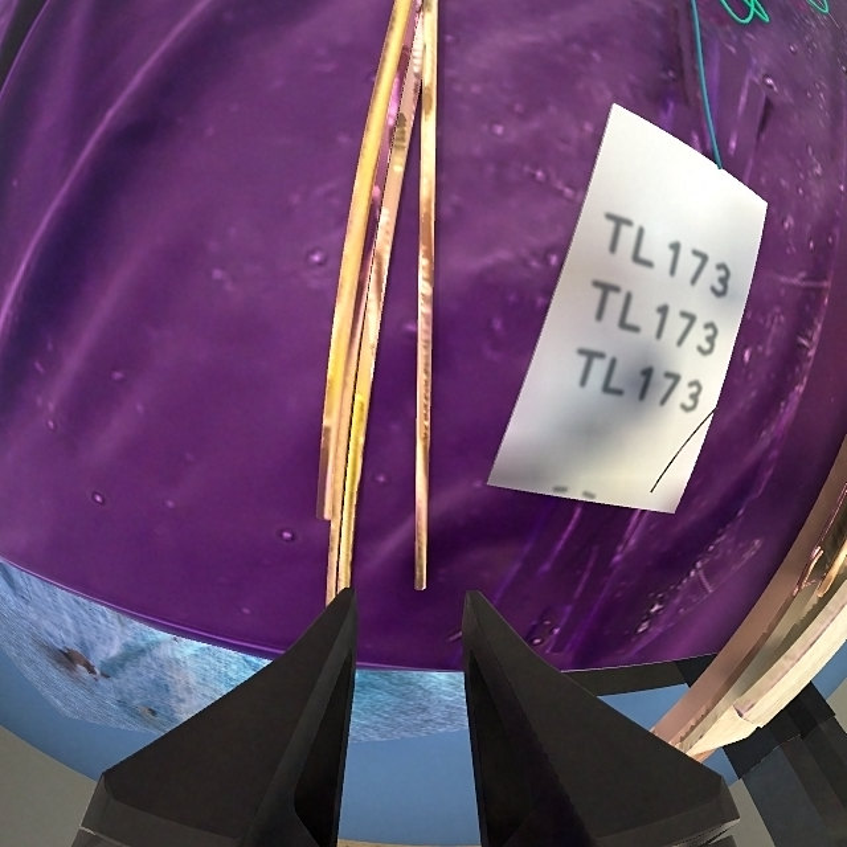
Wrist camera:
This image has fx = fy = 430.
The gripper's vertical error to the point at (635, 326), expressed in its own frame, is 6.5 centimetres up.
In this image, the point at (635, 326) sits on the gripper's right.
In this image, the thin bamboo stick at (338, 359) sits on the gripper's left.
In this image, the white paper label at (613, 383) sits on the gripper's right.
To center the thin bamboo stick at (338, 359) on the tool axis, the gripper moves 1.9 centimetres left and 5.4 centimetres up.
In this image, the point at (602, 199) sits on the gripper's right.
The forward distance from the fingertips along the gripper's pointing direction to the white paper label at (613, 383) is 3.9 centimetres.
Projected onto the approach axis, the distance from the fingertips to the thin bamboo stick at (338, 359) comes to 3.6 centimetres.
